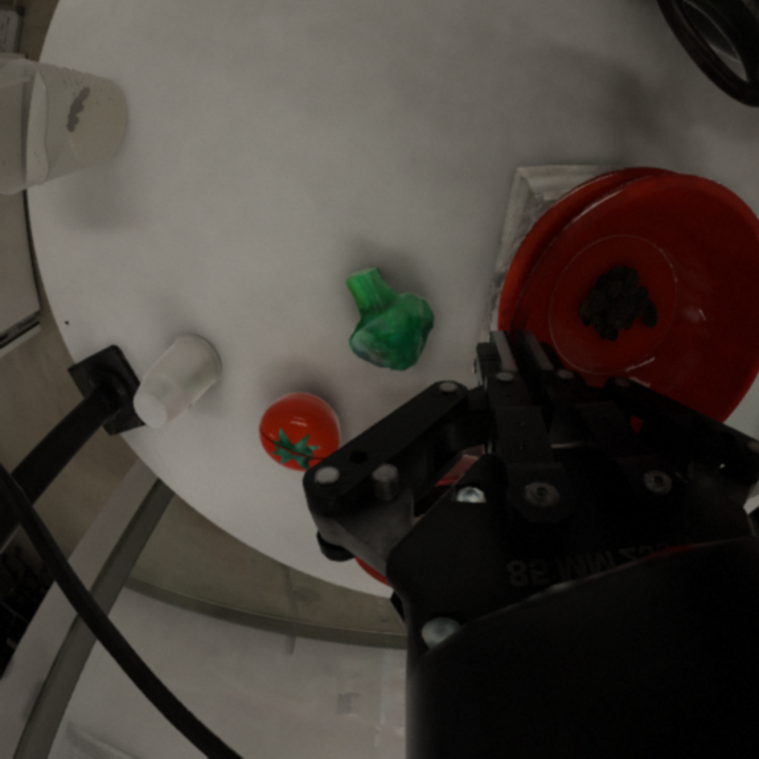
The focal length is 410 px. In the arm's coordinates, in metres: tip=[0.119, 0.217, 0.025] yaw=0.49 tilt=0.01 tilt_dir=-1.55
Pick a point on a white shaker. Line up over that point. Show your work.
White shaker: at (200, 372)
Where the gripper would land: (479, 281)
Error right in the picture ≈ -0.192 m
Error up in the picture ≈ -0.054 m
Picture right, in the arm's axes = (cos(yaw), sin(yaw)) = (cos(0.49), sin(0.49)) = (0.882, 0.471)
Picture up, in the arm's axes = (-sin(yaw), cos(yaw)) = (-0.471, 0.882)
Move = error right * picture right + error up * picture up = -0.192 * (0.882, 0.471) + (-0.054) * (-0.471, 0.882) = (-0.144, -0.138) m
Goal = tip + move = (0.119, 0.217) + (-0.144, -0.138) = (-0.025, 0.079) m
Length of the move = sqrt((-0.144)^2 + (-0.138)^2) = 0.199 m
Lined up already (within 0.02 m)? 0.199 >= 0.02, so no
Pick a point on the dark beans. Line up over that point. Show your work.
Dark beans: at (632, 304)
Where the gripper would land: (479, 281)
Error right in the picture ≈ 0.082 m
Error up in the picture ≈ 0.005 m (as if seen from straight overhead; perspective puts the point's pixel below the landing spot)
Picture right, in the arm's axes = (cos(yaw), sin(yaw)) = (cos(0.49), sin(0.49)) = (0.882, 0.471)
Picture up, in the arm's axes = (-sin(yaw), cos(yaw)) = (-0.471, 0.882)
Move = error right * picture right + error up * picture up = 0.082 * (0.882, 0.471) + 0.005 * (-0.471, 0.882) = (0.070, 0.043) m
Goal = tip + move = (0.119, 0.217) + (0.070, 0.043) = (0.189, 0.260) m
Length of the move = sqrt(0.070^2 + 0.043^2) = 0.082 m
Lined up already (within 0.02 m)? 0.082 >= 0.02, so no
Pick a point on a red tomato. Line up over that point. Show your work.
Red tomato: at (273, 452)
Where the gripper would land: (479, 281)
Error right in the picture ≈ -0.140 m
Error up in the picture ≈ -0.107 m
Picture right, in the arm's axes = (cos(yaw), sin(yaw)) = (cos(0.49), sin(0.49)) = (0.882, 0.471)
Picture up, in the arm's axes = (-sin(yaw), cos(yaw)) = (-0.471, 0.882)
Move = error right * picture right + error up * picture up = -0.140 * (0.882, 0.471) + (-0.107) * (-0.471, 0.882) = (-0.073, -0.160) m
Goal = tip + move = (0.119, 0.217) + (-0.073, -0.160) = (0.046, 0.057) m
Length of the move = sqrt((-0.073)^2 + (-0.160)^2) = 0.176 m
Lined up already (within 0.02 m)? 0.176 >= 0.02, so no
